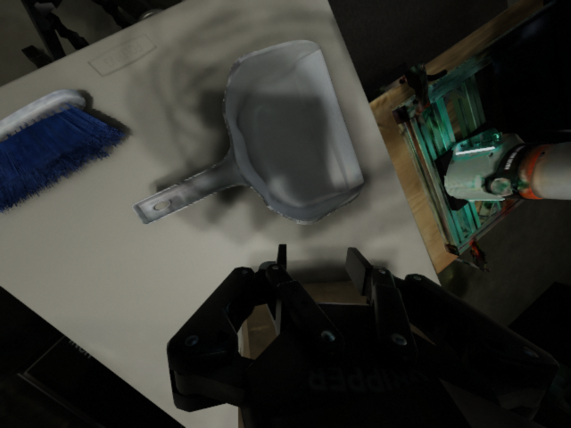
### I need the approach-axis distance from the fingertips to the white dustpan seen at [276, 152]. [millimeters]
Estimated 168 mm.

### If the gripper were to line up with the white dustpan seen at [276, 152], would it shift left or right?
Left!

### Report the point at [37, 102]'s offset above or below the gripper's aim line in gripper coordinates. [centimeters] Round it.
Go 14 cm up.

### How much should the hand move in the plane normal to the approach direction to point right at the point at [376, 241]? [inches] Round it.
The sideways and vertical offset from the gripper's axis to the point at [376, 241] is 6 in to the right and 3 in down.

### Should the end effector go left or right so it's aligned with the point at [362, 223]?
That's right.

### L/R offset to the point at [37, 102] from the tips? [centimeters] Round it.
29 cm to the left, more or less.

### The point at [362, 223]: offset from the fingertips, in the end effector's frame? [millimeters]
You'd move 127 mm to the right, 36 mm down and 205 mm forward.

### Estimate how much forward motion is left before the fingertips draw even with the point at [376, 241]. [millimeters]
211 mm along the approach axis.

